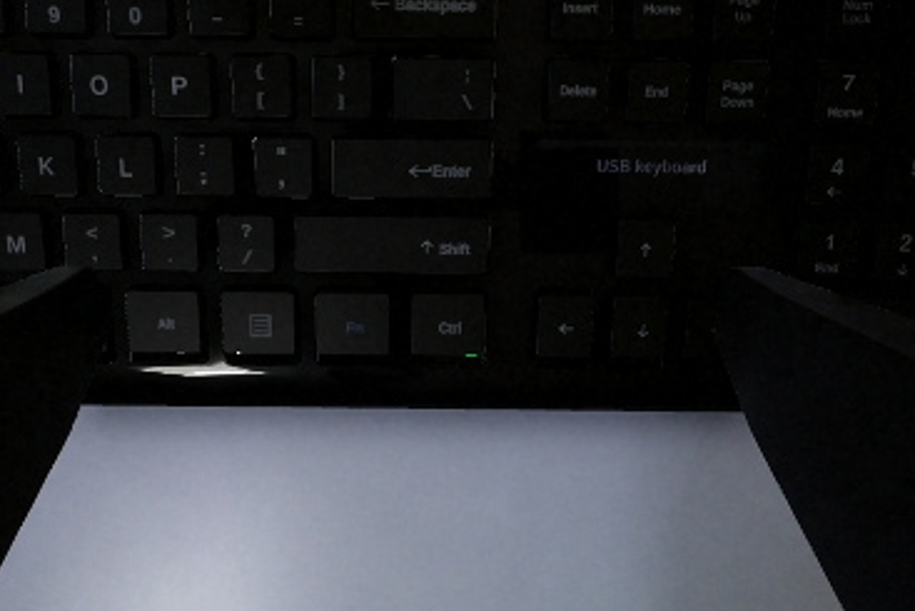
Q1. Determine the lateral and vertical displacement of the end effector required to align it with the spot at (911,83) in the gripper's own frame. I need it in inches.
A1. Centering the claw on the spot at (911,83) means moving it 4.6 inches to the right and 0.4 inches up.

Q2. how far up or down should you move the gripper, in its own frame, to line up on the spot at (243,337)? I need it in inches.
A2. In the gripper's frame, the vertical correction needed to align with the spot at (243,337) is 2.0 inches down.

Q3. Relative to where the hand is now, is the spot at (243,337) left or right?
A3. The spot at (243,337) is positioned to the gripper's left.

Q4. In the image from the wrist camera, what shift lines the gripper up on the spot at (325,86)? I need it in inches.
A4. To point right at the spot at (325,86), I need to shift 0.8 inches to the left and 0.4 inches up.

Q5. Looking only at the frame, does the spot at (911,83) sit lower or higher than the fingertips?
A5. The spot at (911,83) is higher in the frame.

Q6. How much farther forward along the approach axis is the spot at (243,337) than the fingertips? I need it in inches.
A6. In the gripper's forward direction, the gap from the tips to the spot at (243,337) measures 2.9 inches.

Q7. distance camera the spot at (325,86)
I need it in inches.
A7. The z-distance from the camera to the spot at (325,86) is 6.9 inches.

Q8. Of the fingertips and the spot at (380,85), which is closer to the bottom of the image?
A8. The fingertips are closer to the bottom edge than the spot at (380,85).

